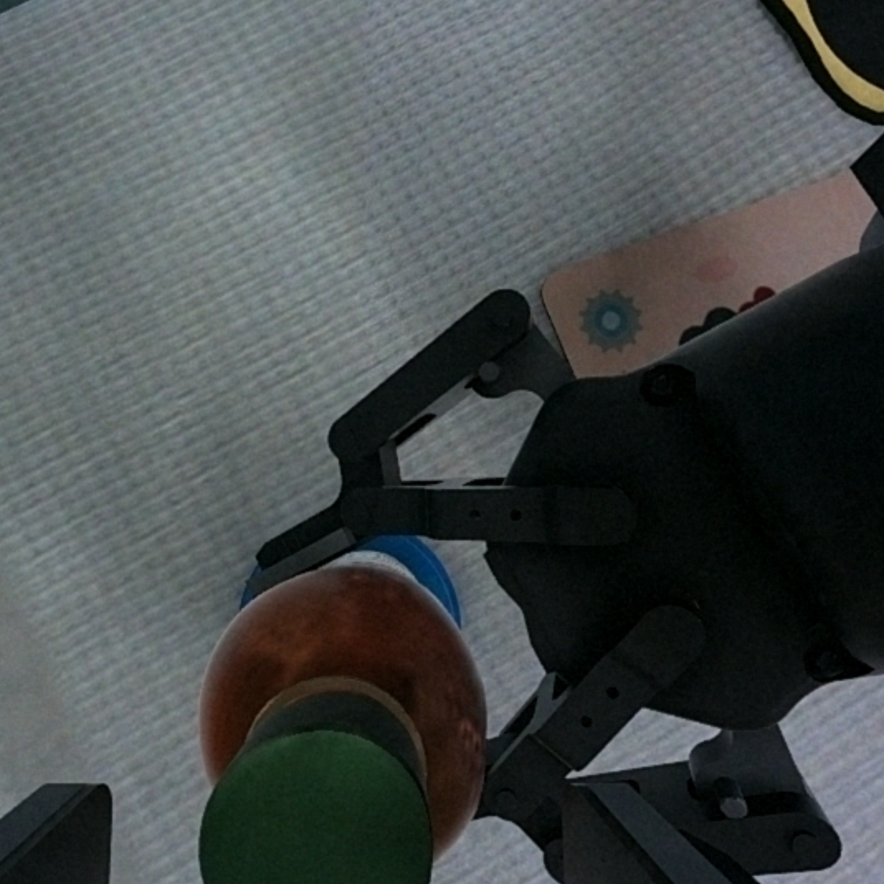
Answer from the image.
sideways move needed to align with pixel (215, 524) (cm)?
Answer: About 7.1 centimeters left.
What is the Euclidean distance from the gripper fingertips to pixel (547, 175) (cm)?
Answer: That's about 33.1 centimeters.
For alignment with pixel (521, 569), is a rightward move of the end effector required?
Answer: Yes
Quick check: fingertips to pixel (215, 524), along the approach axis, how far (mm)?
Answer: About 211 millimeters along the axis.
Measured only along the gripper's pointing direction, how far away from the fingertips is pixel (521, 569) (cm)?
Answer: 6.1 centimeters.
